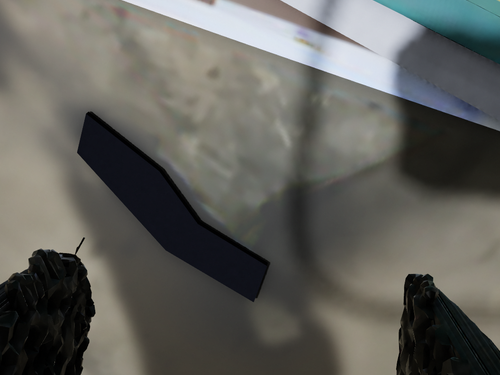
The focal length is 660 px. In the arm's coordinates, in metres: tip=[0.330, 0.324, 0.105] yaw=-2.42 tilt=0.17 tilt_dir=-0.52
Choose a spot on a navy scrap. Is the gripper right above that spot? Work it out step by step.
Navy scrap: at (116, 159)
Where the gripper would land: (309, 48)
Gap right in the image ≈ -0.076 m
Gap up in the image ≈ -0.054 m
Image right, in the arm's axes = (cos(yaw), sin(yaw)) = (cos(-2.42), sin(-2.42)) = (-0.751, -0.661)
Image up, in the arm's axes = (-sin(yaw), cos(yaw)) = (0.661, -0.751)
Move = gap right × image right + gap up × image up = -0.076 × (-0.751, -0.661) + (-0.054) × (0.661, -0.751) = (0.021, 0.091) m
Target = tip + move = (0.330, 0.324) + (0.021, 0.091) = (0.351, 0.415) m
Distance to move = √(0.021² + 0.091²) = 0.093 m
Lined up (within 0.02 m)? 0.093 ≥ 0.02, so no
